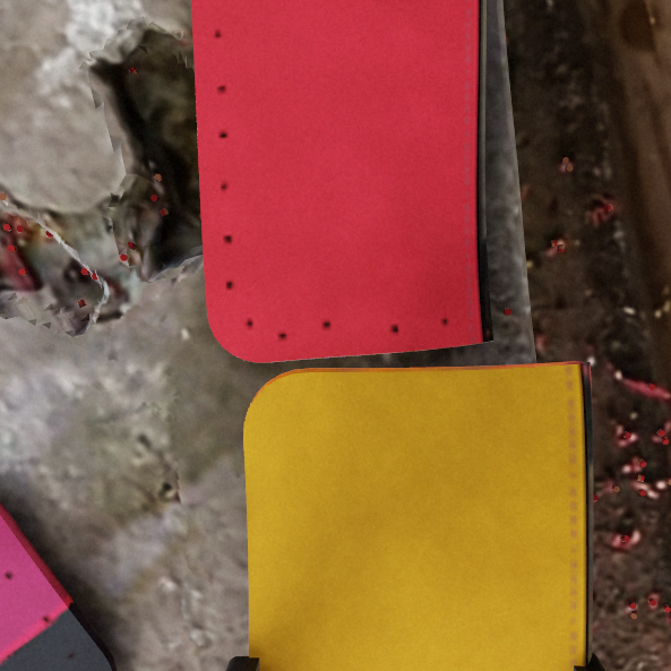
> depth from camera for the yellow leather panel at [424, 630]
16.4 centimeters
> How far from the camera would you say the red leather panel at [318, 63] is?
19.7 centimeters
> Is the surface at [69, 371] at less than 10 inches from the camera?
yes
